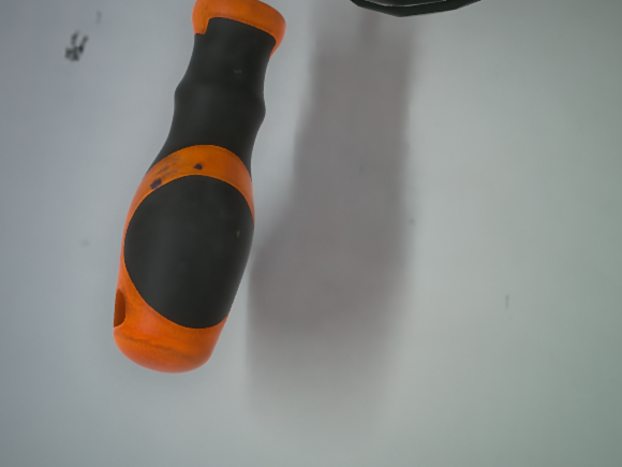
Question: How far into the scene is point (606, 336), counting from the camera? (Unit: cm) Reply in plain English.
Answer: The depth is 56.1 centimetres.

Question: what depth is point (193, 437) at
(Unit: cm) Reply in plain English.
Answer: 55.1 centimetres.

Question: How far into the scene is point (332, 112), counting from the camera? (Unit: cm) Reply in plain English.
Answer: That's 57.1 centimetres.

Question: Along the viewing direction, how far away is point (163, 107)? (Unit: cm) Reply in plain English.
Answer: About 57.0 centimetres.

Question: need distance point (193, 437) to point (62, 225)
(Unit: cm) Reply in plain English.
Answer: It comes to 5.5 centimetres.

